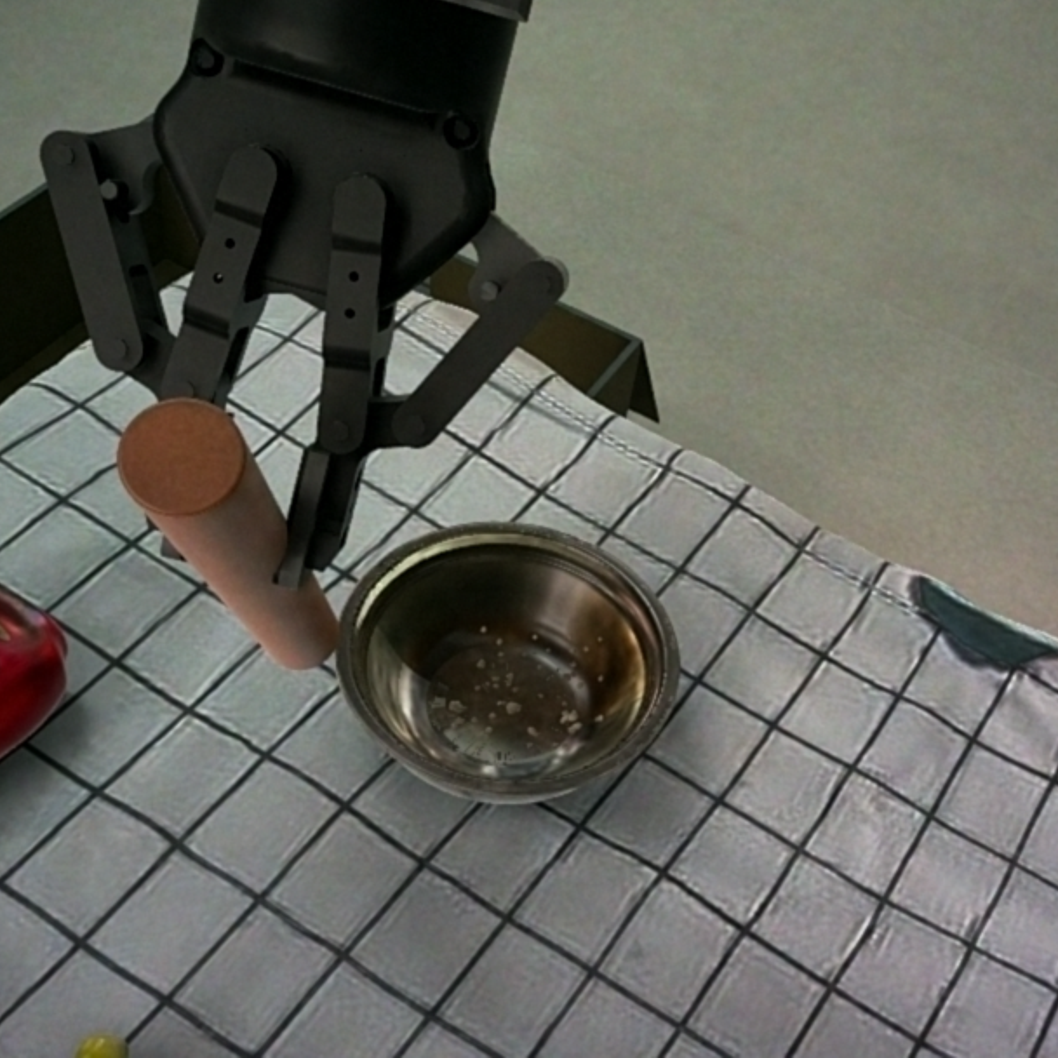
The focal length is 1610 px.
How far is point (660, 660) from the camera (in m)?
0.641
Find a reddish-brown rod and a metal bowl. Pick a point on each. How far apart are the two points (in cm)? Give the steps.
Reddish-brown rod: pixel (225, 536), depth: about 35.7 cm
Metal bowl: pixel (583, 648), depth: about 67.2 cm
Gap across the image: about 7.4 cm
Depth gap = 67.2 - 35.7 = 31.5 cm
Straight-line distance = sqrt(gap across the image^2 + depth gap^2) = sqrt(7.4^2 + 31.5^2) = 32.4 cm
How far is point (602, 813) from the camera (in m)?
0.636
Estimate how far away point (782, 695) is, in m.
0.695
